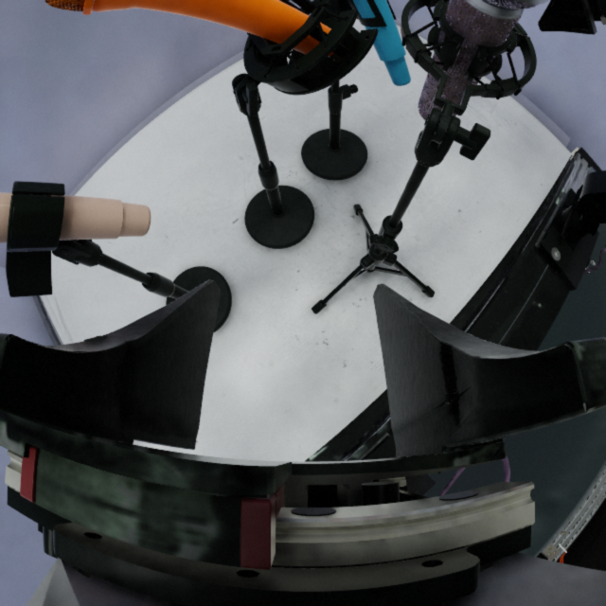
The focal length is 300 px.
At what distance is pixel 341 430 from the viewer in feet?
1.337

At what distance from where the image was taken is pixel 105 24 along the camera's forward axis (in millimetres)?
285

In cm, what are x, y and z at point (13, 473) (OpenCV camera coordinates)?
(-4.6, 2.7, 2.7)

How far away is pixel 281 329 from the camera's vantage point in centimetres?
43.7

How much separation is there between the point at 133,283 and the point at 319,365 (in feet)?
1.117

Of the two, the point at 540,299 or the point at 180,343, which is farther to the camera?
the point at 540,299

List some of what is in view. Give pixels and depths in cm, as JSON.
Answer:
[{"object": "blue microphone", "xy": [391, 36], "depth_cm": 20.7}, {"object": "black tripod microphone stand", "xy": [441, 130], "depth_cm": 13.6}]

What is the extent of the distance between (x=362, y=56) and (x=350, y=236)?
30.6cm

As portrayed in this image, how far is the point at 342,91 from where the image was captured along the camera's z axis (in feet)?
1.095

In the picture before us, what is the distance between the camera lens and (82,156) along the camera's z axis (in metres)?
0.479

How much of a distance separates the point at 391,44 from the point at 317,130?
0.292 meters

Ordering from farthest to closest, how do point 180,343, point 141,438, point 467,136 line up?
point 467,136
point 180,343
point 141,438

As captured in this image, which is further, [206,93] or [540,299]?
[206,93]

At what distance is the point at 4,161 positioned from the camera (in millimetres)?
322

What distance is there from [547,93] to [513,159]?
0.926 ft

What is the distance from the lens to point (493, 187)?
0.458 m

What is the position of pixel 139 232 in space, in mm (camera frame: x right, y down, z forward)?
(-120, -52, 196)

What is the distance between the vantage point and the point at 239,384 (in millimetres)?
426
